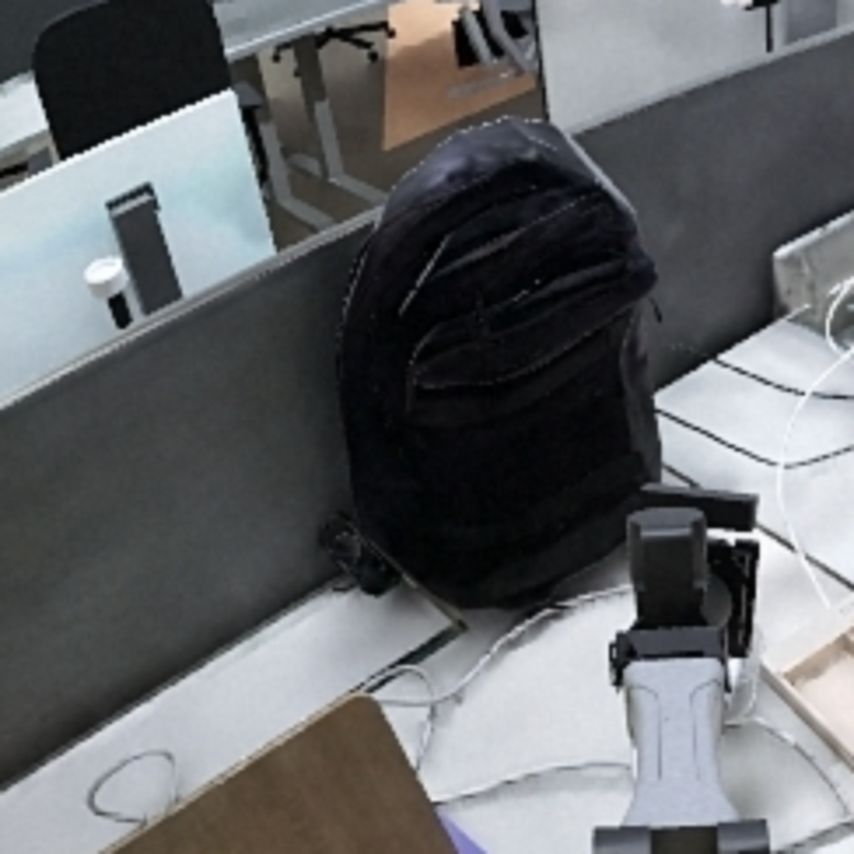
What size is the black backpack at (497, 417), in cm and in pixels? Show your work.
True size ≈ 51.5 cm
Edge pixels: (480, 608), (524, 119)
Size in pixels = √((524 - 480)² + (608 - 119)²) = 491 px
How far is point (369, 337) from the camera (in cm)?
103.6
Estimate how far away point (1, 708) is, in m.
1.06
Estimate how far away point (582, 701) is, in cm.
112.3
